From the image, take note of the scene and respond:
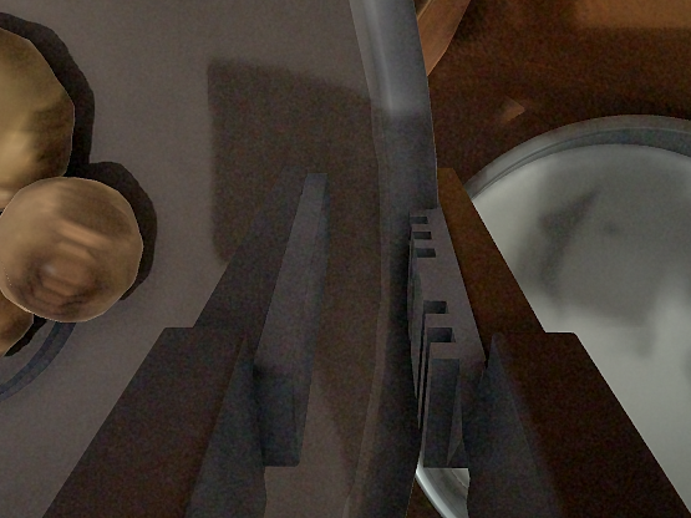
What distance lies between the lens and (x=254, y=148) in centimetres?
12.2

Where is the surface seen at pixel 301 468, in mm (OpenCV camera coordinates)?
(-8, 38, 97)

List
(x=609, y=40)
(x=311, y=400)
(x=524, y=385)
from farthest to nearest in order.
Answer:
(x=609, y=40) > (x=311, y=400) > (x=524, y=385)

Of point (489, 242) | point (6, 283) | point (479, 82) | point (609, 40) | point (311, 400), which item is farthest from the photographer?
point (479, 82)

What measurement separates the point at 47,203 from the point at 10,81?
0.030 meters

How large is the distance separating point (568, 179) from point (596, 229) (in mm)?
37

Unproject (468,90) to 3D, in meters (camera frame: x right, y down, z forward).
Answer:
(0.101, -0.137, 0.439)

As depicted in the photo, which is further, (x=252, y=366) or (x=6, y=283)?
(x=6, y=283)

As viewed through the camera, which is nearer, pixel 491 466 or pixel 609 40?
pixel 491 466

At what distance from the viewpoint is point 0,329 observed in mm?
144

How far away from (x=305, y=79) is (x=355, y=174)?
0.084 feet

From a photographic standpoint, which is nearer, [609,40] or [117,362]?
[117,362]

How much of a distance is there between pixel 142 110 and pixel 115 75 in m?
0.012

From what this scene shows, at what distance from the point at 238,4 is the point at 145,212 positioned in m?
0.066

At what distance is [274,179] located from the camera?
11.8cm

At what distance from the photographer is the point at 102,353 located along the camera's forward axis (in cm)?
15.7

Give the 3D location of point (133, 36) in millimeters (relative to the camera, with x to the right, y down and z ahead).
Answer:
(-53, -56, 139)

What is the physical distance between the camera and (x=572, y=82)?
378mm

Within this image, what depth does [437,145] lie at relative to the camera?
441 millimetres

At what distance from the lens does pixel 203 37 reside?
0.410ft

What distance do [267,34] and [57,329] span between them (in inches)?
4.20

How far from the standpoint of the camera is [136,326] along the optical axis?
15.3 cm

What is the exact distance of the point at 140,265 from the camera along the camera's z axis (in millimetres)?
154
